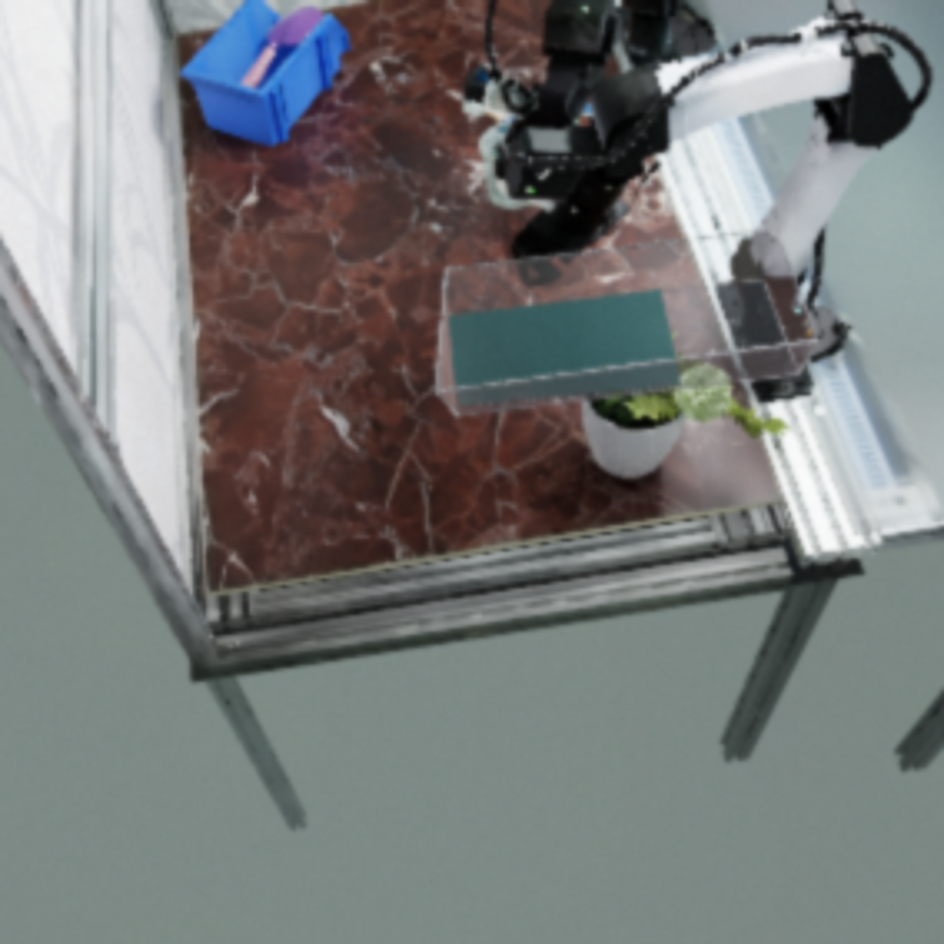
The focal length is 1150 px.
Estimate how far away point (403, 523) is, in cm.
141.9
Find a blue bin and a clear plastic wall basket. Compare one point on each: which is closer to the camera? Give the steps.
Blue bin: pixel (290, 94), depth: about 177.7 cm
Clear plastic wall basket: pixel (709, 294), depth: about 110.6 cm
Depths: 110.6 < 177.7
Closer to the camera: clear plastic wall basket
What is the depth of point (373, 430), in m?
1.497
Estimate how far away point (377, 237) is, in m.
1.674
